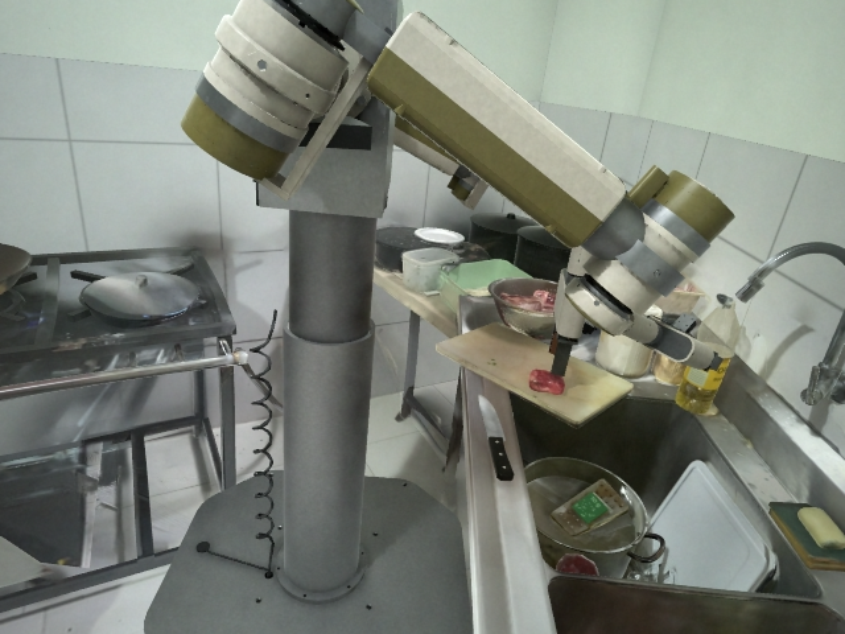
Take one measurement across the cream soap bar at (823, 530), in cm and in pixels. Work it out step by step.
True size ~ 7.1 cm
Edges: (806, 507), (837, 549)
Size in the image = sqrt((837 - 806)**2 + (549 - 507)**2) = 52 px
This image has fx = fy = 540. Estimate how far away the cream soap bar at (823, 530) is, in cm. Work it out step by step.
Depth = focal length * true size / size in the image = 540 * 7.1 / 52 = 73.7 cm
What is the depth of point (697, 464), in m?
1.030
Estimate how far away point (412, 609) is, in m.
1.092
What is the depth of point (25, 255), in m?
1.330
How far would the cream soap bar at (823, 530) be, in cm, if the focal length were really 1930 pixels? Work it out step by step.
Depth = focal length * true size / size in the image = 1930 * 7.1 / 52 = 263.5 cm
